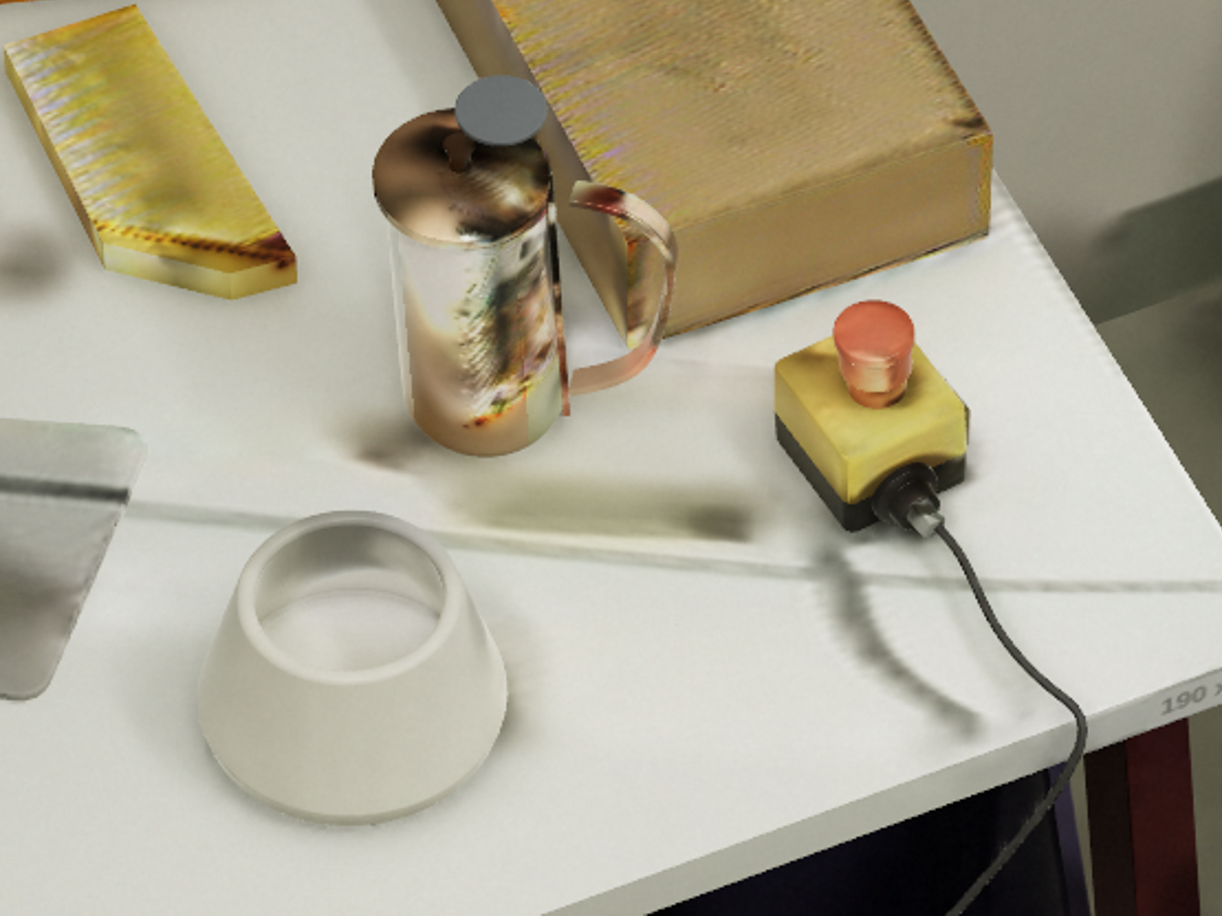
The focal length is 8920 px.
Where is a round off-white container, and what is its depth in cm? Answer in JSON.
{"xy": [355, 663], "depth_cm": 424.1}
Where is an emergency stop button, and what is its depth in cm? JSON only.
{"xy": [884, 421], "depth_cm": 429.2}
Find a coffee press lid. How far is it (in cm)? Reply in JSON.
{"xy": [492, 190], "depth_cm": 424.2}
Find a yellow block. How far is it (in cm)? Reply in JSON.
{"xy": [131, 93], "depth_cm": 448.2}
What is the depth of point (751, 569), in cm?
430.2
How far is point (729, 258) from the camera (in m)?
4.381
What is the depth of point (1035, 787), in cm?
469.5
